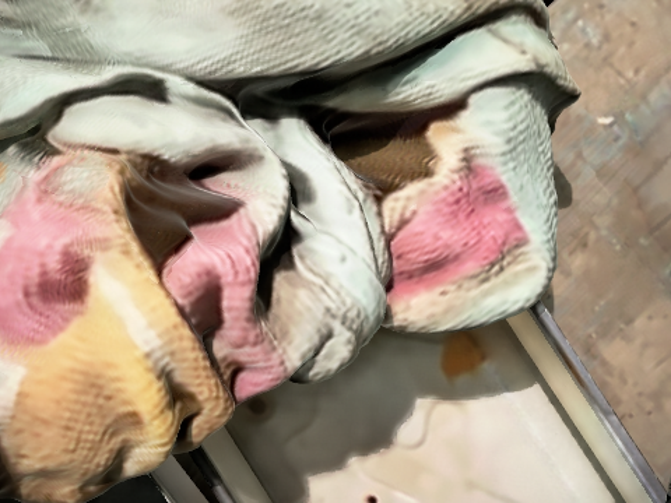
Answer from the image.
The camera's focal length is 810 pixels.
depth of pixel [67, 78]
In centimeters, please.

28.4 centimetres.

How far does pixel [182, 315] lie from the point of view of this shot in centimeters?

23.1 centimetres.

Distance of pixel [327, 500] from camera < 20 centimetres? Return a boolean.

False

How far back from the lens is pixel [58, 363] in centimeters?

23.8 centimetres.

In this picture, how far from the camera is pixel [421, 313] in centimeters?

27.6 centimetres.

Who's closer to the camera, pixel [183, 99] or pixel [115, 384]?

Pixel [115, 384].

